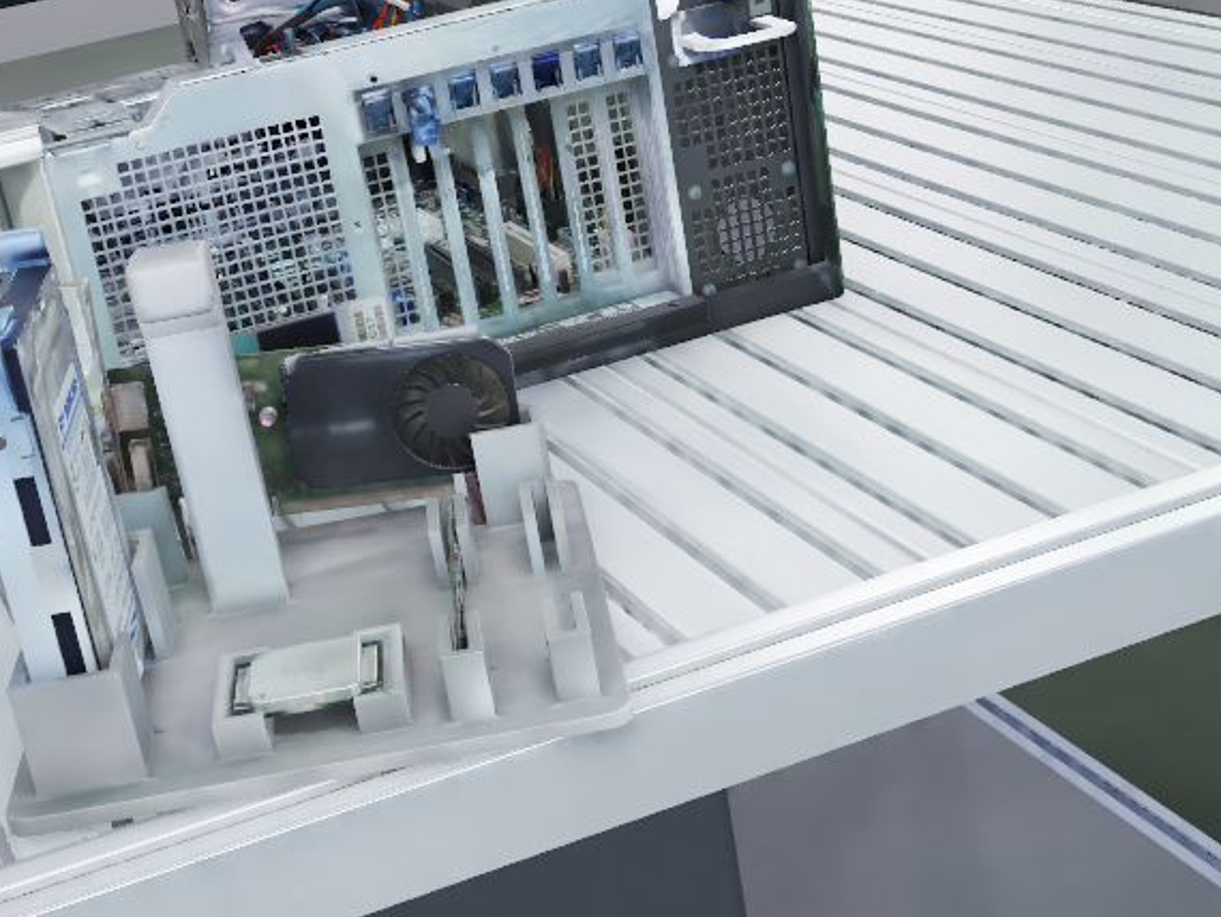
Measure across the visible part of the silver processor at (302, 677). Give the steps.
Real span ≈ 5.2 cm
Endpoints: (233, 689), (383, 663)
Span in the image = √((383 - 233)² + (689 - 663)²) = 152 px
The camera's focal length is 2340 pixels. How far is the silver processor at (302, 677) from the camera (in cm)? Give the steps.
Depth = focal length · real span / span in the image = 2340 · 5.2 / 152 = 80.1 cm
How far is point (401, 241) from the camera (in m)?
1.25
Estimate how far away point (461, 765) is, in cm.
76.8
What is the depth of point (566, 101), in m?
1.10
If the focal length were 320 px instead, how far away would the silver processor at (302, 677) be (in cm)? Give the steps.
Depth = focal length · real span / span in the image = 320 · 5.2 / 152 = 10.9 cm
